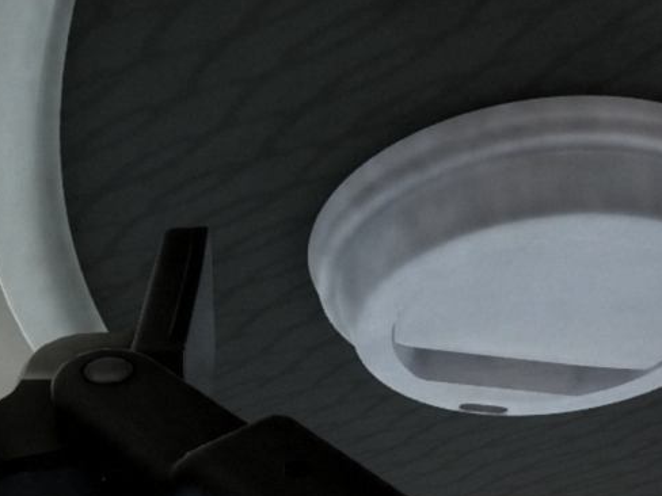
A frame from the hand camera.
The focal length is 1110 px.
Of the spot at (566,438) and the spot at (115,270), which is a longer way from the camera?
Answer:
The spot at (566,438)
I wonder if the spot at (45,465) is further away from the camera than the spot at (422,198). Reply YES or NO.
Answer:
NO
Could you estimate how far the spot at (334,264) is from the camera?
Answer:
~217 mm
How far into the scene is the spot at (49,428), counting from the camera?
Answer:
~113 mm
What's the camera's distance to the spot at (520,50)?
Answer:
~182 mm
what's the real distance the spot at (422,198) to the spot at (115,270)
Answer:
~71 mm
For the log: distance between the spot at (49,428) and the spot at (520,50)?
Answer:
~105 mm
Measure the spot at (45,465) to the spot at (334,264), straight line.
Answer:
~113 mm
